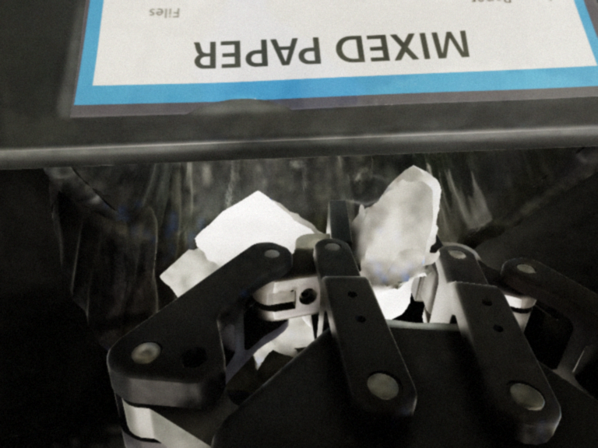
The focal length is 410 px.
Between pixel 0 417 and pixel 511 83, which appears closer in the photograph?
pixel 511 83

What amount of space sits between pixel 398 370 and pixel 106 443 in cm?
24.7

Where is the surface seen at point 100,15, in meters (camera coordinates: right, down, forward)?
(-0.111, -0.116, 0.228)

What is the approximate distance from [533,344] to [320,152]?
0.434ft

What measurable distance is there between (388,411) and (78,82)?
0.729 feet

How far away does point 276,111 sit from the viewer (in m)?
0.208

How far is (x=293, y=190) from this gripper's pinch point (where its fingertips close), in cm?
41.6

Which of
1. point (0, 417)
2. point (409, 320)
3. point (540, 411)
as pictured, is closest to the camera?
point (540, 411)

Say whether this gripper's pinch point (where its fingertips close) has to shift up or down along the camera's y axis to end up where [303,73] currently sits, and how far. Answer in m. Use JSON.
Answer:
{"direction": "up", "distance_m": 0.080}

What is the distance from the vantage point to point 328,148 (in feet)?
0.694

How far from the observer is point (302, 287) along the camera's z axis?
0.122 m

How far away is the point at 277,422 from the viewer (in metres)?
0.072

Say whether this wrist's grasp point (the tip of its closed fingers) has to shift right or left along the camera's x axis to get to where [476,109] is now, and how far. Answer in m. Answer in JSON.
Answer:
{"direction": "right", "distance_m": 0.060}

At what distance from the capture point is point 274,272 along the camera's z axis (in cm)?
11.4

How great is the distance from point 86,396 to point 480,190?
0.418m

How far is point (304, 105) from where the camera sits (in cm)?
20.9

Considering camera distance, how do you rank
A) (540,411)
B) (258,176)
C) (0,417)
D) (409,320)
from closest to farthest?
1. (540,411)
2. (0,417)
3. (258,176)
4. (409,320)

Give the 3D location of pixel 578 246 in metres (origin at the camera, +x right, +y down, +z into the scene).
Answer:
(0.229, 0.018, 0.335)

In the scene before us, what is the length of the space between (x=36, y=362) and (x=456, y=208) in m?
0.434

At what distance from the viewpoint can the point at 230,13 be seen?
22.9 cm

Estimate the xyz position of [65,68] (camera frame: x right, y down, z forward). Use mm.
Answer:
(-125, -83, 218)

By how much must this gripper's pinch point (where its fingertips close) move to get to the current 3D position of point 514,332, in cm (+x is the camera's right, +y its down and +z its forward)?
(1.6, 2.3, -8.3)

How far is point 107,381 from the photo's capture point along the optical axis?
0.396 m

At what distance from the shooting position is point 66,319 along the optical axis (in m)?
0.333

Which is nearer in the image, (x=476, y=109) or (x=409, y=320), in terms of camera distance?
(x=476, y=109)
